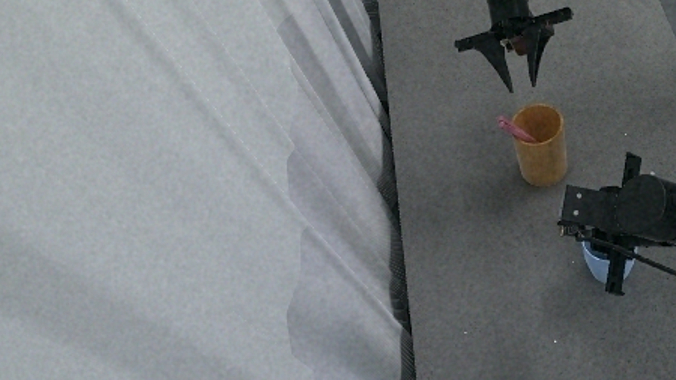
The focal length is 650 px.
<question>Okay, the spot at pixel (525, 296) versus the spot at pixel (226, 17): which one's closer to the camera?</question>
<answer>The spot at pixel (226, 17)</answer>
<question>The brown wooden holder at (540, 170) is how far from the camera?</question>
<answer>About 106.2 cm</answer>
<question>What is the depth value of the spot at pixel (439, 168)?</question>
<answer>About 120.3 cm</answer>
